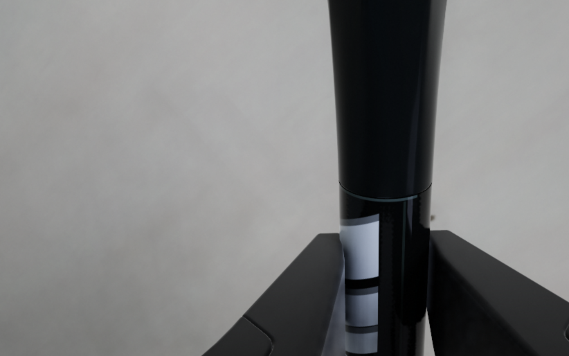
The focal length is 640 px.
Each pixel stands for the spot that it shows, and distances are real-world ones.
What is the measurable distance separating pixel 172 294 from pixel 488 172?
130 millimetres

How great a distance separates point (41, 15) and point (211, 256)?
0.335ft

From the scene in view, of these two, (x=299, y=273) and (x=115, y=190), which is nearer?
(x=299, y=273)

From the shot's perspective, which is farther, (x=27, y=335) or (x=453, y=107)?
(x=27, y=335)

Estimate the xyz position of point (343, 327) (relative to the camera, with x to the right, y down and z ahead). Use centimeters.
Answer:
(0.9, 2.2, 9.5)

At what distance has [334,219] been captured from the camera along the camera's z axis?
0.698 ft

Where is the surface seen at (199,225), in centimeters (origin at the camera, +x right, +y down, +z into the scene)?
(-3.1, 1.7, 23.2)

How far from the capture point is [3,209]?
0.260 metres

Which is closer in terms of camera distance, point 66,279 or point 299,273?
point 299,273

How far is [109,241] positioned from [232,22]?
10.3cm

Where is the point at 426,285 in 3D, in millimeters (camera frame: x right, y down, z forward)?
(23, 18, 104)

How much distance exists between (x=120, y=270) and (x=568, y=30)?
0.181m

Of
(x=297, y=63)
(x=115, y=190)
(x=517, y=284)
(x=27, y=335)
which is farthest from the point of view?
(x=27, y=335)

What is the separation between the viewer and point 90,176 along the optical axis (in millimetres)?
240

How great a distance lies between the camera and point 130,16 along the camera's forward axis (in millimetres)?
208

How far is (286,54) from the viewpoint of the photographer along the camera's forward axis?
19.6 centimetres

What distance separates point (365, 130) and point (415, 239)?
2.0 cm

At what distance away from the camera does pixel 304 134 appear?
20.4cm

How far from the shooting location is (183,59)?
0.208 m

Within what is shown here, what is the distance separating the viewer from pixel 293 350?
0.068 m

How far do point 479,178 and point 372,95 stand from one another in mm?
115

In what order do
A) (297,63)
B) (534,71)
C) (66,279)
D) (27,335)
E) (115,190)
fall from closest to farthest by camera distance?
(534,71) → (297,63) → (115,190) → (66,279) → (27,335)

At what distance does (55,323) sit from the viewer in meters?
0.277
